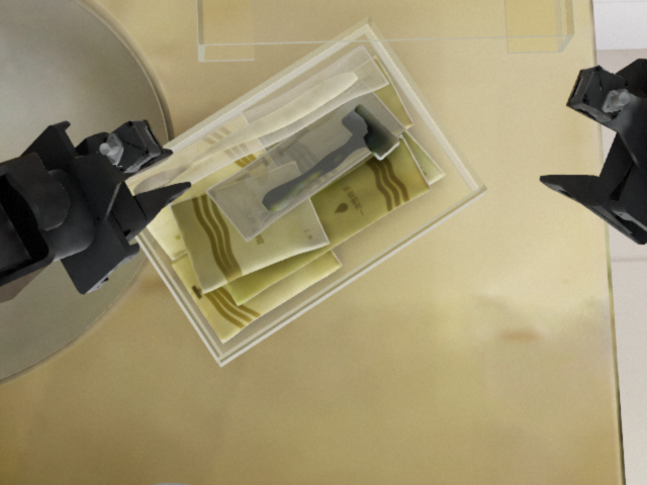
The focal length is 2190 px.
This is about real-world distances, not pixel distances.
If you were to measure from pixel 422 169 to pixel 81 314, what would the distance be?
28.1 cm

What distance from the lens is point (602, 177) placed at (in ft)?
4.482

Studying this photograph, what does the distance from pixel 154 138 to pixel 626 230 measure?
0.305m

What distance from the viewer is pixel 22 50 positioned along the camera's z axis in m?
1.753

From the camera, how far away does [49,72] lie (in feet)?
5.741

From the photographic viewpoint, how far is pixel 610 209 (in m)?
1.364

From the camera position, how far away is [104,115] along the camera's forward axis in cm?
172.4

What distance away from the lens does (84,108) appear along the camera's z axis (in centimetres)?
173.8

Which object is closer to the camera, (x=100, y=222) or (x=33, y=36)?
(x=100, y=222)

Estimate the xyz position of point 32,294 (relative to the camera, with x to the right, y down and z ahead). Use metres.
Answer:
(-0.225, 0.040, 1.692)

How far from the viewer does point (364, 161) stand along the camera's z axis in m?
1.585

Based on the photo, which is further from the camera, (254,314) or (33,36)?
(33,36)

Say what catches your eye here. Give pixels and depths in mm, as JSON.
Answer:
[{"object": "long translucent packet", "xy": [290, 112], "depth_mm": 1521}, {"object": "packaged razor", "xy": [370, 127], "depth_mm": 1577}]

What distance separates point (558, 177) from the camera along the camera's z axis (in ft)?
4.638

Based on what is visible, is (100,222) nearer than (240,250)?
Yes

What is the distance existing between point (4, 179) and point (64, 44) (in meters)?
0.344

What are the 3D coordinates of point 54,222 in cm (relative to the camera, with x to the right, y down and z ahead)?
(-17.2, -1.3, 139.4)

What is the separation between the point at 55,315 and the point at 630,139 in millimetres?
525
